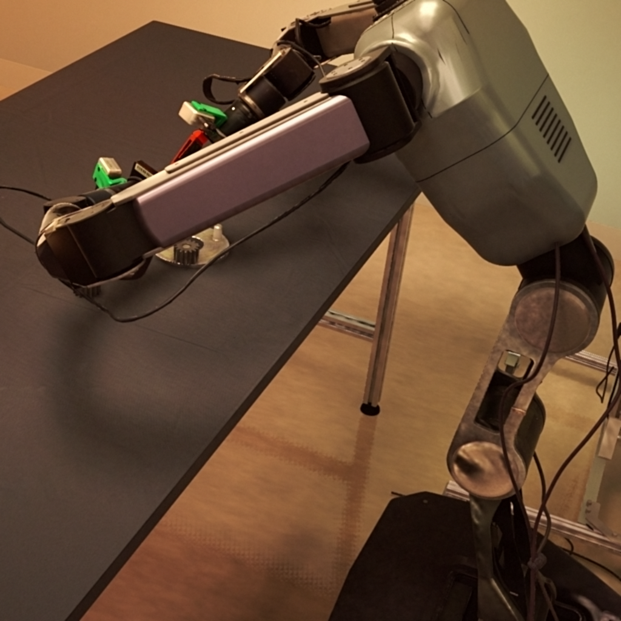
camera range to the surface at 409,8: 1.37 meters
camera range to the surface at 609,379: 3.22 meters
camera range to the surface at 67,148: 2.12 meters
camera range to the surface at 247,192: 1.27 meters
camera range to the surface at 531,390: 1.61 meters
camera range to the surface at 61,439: 1.41 meters
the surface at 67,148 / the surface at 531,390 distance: 1.05 meters
